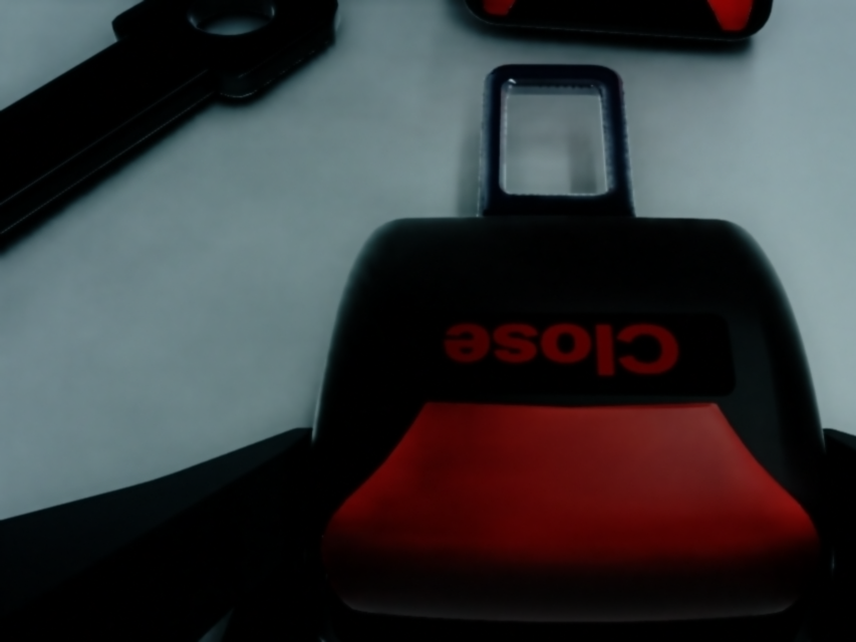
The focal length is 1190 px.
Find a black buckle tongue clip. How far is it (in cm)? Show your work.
Pixel: (610, 477)
Edge pixels: (327, 353), (806, 353)
Span in the image = 806 - 327 = 479 px
Physical span ≈ 4.6 cm
Distance from the camera = focal length × physical span / span in the image = 1190 × 4.6 / 479 = 11.4 cm
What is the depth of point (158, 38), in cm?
19.0
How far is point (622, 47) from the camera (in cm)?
19.9
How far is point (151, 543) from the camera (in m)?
0.073
